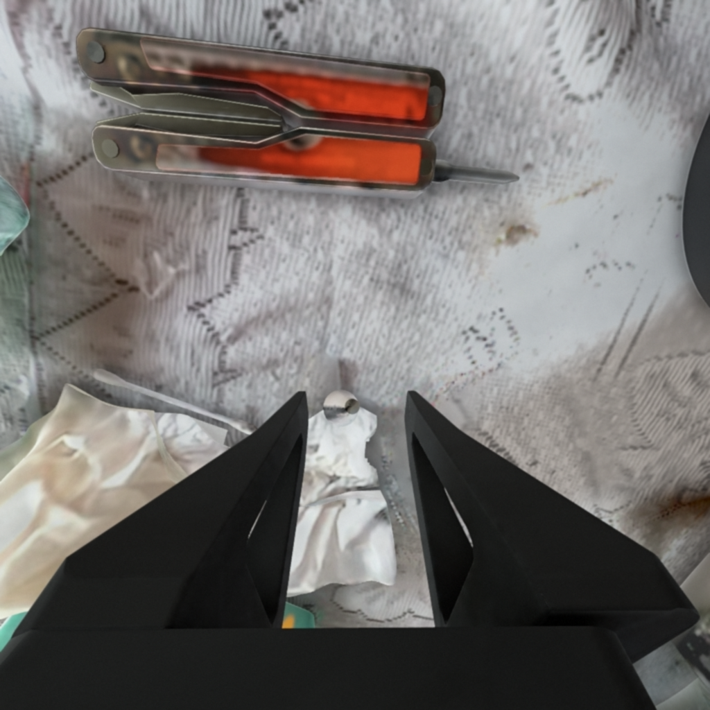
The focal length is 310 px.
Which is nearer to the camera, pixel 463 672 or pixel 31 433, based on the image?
pixel 463 672

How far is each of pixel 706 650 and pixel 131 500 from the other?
24.3 centimetres

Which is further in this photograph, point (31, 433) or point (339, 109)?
point (31, 433)

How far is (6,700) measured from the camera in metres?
0.03

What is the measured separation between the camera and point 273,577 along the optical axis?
0.08 m

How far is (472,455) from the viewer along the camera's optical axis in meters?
0.07

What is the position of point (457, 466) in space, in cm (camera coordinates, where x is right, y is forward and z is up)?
(2.1, 6.3, -2.3)

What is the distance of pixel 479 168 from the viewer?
0.10 m

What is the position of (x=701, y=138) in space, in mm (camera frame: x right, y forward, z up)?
(117, 106, 73)

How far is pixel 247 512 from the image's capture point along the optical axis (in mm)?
57

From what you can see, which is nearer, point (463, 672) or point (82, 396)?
point (463, 672)

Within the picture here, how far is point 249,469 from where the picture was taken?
6.2cm

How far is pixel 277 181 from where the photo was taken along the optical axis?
3.86 inches

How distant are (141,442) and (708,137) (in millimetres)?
236

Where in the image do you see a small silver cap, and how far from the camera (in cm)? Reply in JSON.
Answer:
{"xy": [348, 408], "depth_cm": 12.0}

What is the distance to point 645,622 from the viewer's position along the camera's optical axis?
0.04 meters

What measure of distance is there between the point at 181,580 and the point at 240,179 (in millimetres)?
103

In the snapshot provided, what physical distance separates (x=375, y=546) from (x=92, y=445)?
0.12m
